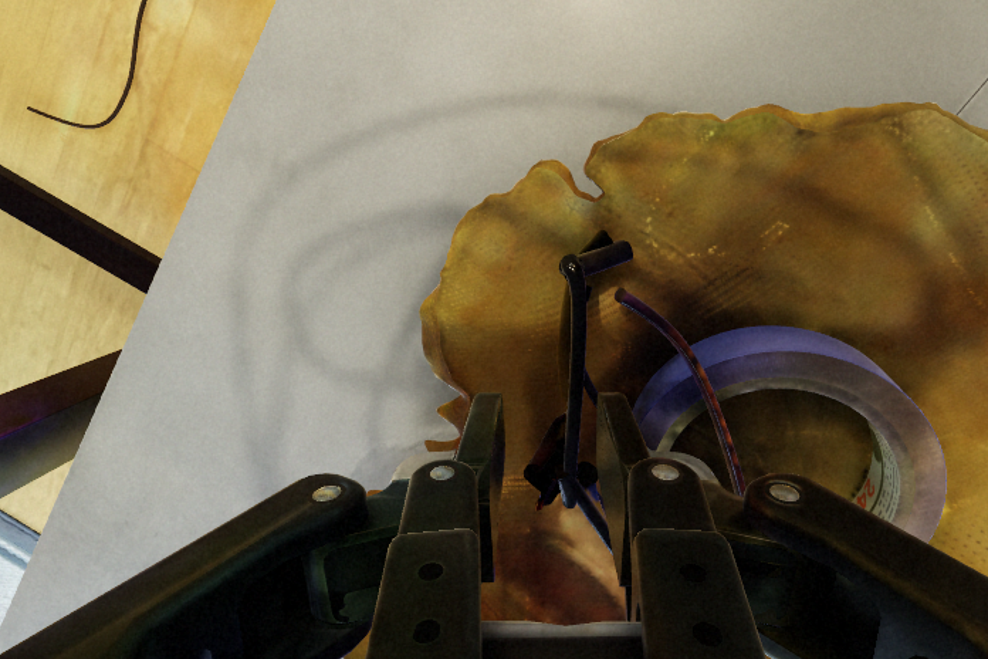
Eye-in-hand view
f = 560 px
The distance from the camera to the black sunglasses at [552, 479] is 16cm.
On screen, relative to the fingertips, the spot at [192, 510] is lower.
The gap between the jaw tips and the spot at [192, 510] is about 23cm.
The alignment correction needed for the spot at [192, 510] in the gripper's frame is 17cm left and 10cm down.
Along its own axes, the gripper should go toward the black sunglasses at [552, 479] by 0cm right and 2cm down.
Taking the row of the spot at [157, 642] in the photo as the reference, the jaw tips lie above it.
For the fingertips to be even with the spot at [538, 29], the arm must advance 8cm.
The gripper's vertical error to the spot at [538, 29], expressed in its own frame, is 11cm up.
